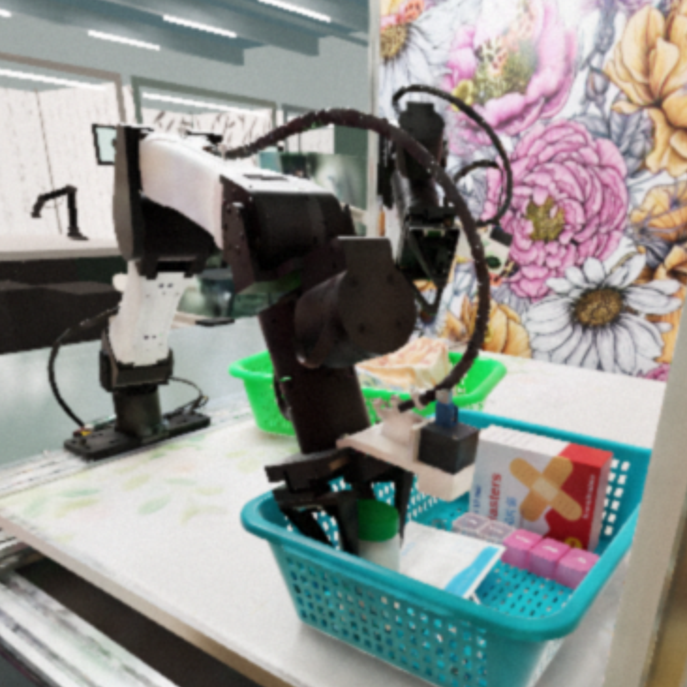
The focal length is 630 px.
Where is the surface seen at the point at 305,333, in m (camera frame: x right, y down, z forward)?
(-0.023, -0.004, 0.414)

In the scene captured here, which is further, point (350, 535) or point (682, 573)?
point (350, 535)

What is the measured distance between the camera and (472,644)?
358 millimetres

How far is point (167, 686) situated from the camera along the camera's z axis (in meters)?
0.484

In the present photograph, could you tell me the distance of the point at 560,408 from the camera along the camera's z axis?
42.33 inches

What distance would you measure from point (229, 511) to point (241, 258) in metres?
0.341

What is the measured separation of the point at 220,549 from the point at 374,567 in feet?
0.900

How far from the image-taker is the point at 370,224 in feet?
5.818

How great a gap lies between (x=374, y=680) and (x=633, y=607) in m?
0.312

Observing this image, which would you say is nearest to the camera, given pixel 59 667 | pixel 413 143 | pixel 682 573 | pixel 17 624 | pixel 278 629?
pixel 682 573

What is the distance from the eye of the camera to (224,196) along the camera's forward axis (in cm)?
48.3

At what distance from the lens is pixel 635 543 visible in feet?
0.527

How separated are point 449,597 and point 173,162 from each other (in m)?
0.423

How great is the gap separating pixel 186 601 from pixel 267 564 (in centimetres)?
8.7

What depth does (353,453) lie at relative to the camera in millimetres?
441

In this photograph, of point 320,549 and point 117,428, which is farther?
point 117,428

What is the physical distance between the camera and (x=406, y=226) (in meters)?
0.801

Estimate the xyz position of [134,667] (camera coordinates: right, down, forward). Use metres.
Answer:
(-0.181, 0.277, 0.507)

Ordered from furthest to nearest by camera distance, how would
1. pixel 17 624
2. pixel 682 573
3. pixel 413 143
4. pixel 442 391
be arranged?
1. pixel 17 624
2. pixel 413 143
3. pixel 442 391
4. pixel 682 573

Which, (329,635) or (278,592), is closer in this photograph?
(329,635)

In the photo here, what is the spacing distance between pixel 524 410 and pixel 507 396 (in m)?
0.080

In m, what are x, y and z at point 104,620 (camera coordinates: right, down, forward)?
(-0.247, 0.284, 0.619)

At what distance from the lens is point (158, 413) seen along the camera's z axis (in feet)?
2.999
